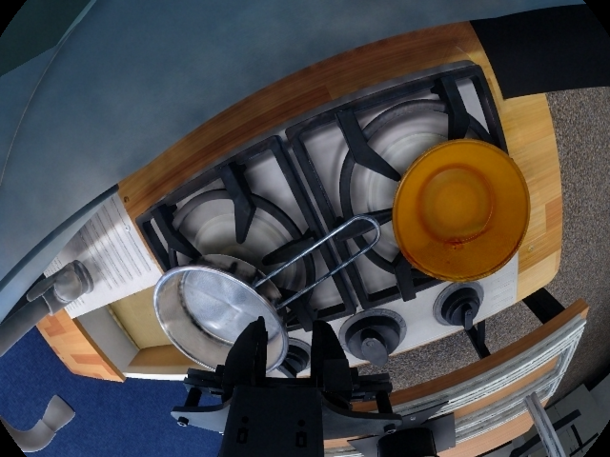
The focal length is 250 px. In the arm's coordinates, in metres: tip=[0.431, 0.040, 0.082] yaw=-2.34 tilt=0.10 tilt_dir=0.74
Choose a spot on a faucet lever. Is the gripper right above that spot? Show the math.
Faucet lever: pixel (71, 288)
Spot straight below the gripper: (296, 302)
Error right in the image ~ -0.251 m
Error up in the image ~ -0.019 m (measured parallel to the ground, though from here the point appears above the landing spot)
Image right, in the arm's axes = (cos(yaw), sin(yaw)) = (cos(-2.34), sin(-2.34)) = (-0.696, -0.718)
Image up, in the arm's axes = (-sin(yaw), cos(yaw)) = (0.718, -0.696)
Move = error right * image right + error up * image up = -0.251 * (-0.696, -0.718) + (-0.019) * (0.718, -0.696) = (0.161, 0.193) m
Target = tip + move = (0.431, 0.040) + (0.161, 0.193) = (0.592, 0.233) m
Length of the move = sqrt(0.161**2 + 0.193**2) = 0.251 m
Lined up (within 0.02 m)? 0.251 >= 0.02, so no
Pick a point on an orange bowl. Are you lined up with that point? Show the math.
Orange bowl: pixel (434, 212)
Spot straight below the gripper: (296, 302)
Error right in the image ~ 0.085 m
Error up in the image ~ 0.067 m
Image right, in the arm's axes = (cos(yaw), sin(yaw)) = (cos(-2.34), sin(-2.34)) = (-0.696, -0.718)
Image up, in the arm's axes = (-sin(yaw), cos(yaw)) = (0.718, -0.696)
Move = error right * image right + error up * image up = 0.085 * (-0.696, -0.718) + 0.067 * (0.718, -0.696) = (-0.011, -0.108) m
Target = tip + move = (0.431, 0.040) + (-0.011, -0.108) = (0.420, -0.068) m
Length of the move = sqrt((-0.011)**2 + (-0.108)**2) = 0.109 m
Lined up (within 0.02 m)? 0.109 >= 0.02, so no
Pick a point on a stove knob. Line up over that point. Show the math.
Stove knob: pixel (453, 311)
Spot straight below the gripper: (296, 302)
Error right in the image ~ 0.122 m
Error up in the image ~ -0.013 m
Image right, in the arm's axes = (cos(yaw), sin(yaw)) = (cos(-2.34), sin(-2.34)) = (-0.696, -0.718)
Image up, in the arm's axes = (-sin(yaw), cos(yaw)) = (0.718, -0.696)
Move = error right * image right + error up * image up = 0.122 * (-0.696, -0.718) + (-0.013) * (0.718, -0.696) = (-0.094, -0.079) m
Target = tip + move = (0.431, 0.040) + (-0.094, -0.079) = (0.337, -0.039) m
Length of the move = sqrt((-0.094)**2 + (-0.079)**2) = 0.123 m
Lined up before moving (within 0.02 m)? 0.123 >= 0.02, so no
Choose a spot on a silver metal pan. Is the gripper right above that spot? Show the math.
Silver metal pan: pixel (204, 307)
Spot straight below the gripper: (296, 302)
Error right in the image ~ -0.072 m
Error up in the image ~ -0.012 m
Image right, in the arm's axes = (cos(yaw), sin(yaw)) = (cos(-2.34), sin(-2.34)) = (-0.696, -0.718)
Image up, in the arm's axes = (-sin(yaw), cos(yaw)) = (0.718, -0.696)
Move = error right * image right + error up * image up = -0.072 * (-0.696, -0.718) + (-0.012) * (0.718, -0.696) = (0.041, 0.060) m
Target = tip + move = (0.431, 0.040) + (0.041, 0.060) = (0.472, 0.100) m
Length of the move = sqrt(0.041**2 + 0.060**2) = 0.073 m
Lined up (within 0.02 m)? 0.073 >= 0.02, so no
